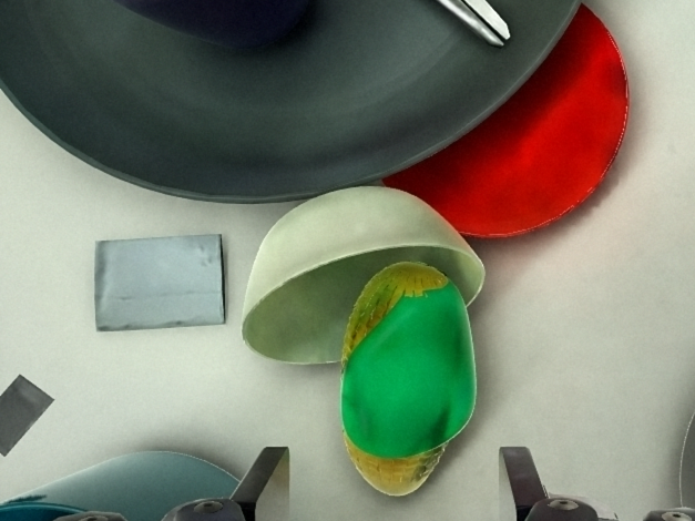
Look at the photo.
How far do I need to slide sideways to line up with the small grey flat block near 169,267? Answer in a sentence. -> To line the gripper up with the small grey flat block near 169,267, it needs to move 9.3 centimeters to the left.
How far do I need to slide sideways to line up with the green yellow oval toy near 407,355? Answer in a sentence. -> To line the gripper up with the green yellow oval toy near 407,355, it needs to move 0.1 centimeters to the right.
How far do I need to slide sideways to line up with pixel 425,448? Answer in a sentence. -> To line the gripper up with pixel 425,448, it needs to move 0.7 centimeters to the right.
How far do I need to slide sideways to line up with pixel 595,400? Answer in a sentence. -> To line the gripper up with pixel 595,400, it needs to move 6.9 centimeters to the right.
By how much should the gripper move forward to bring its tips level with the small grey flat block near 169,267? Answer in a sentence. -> In the pointing direction, the distance still to close between the jaws and the small grey flat block near 169,267 is 10.8 centimeters.
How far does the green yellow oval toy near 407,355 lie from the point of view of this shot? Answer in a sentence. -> The z-distance from the camera to the green yellow oval toy near 407,355 is 23.5 centimeters.
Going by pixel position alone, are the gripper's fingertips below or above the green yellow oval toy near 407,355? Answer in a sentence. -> The gripper's fingertips appear below the green yellow oval toy near 407,355 in the camera image.
